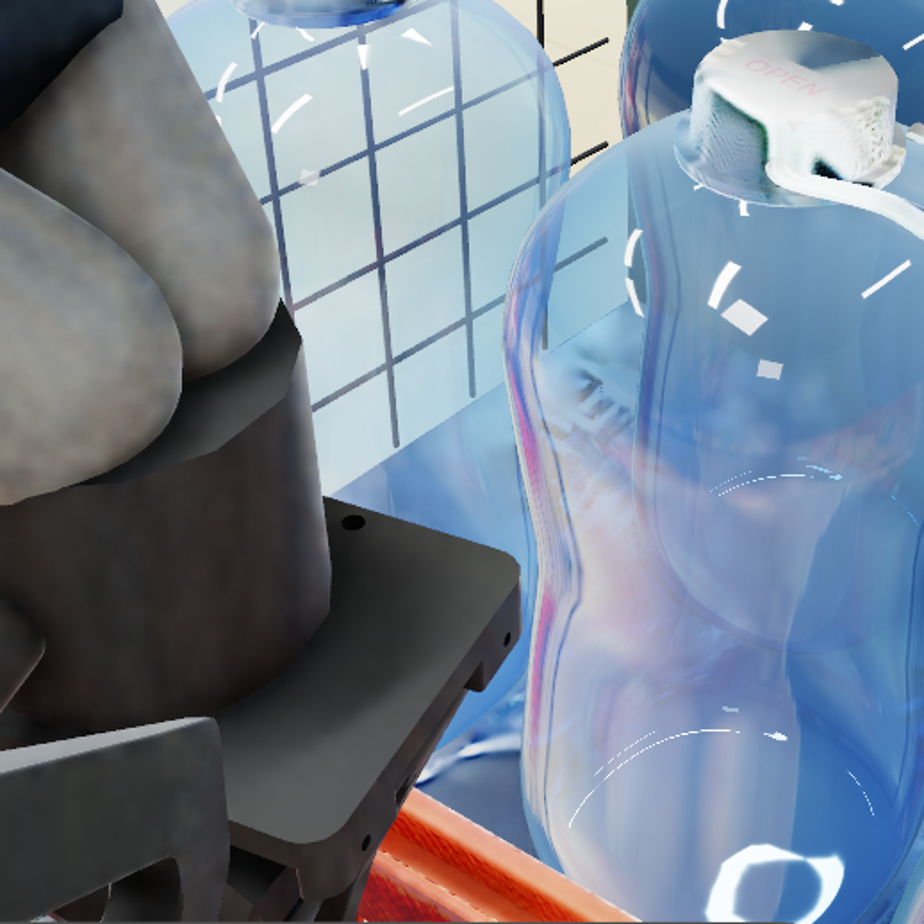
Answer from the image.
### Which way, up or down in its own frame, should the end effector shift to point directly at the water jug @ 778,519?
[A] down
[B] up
A

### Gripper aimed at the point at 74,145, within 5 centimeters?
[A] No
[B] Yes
A

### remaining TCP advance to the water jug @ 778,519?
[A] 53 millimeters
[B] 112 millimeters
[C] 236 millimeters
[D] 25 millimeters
C

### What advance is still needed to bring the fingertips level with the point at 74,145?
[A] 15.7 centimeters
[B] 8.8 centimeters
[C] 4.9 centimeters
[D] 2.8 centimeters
B

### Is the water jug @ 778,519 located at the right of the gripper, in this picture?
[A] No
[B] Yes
B

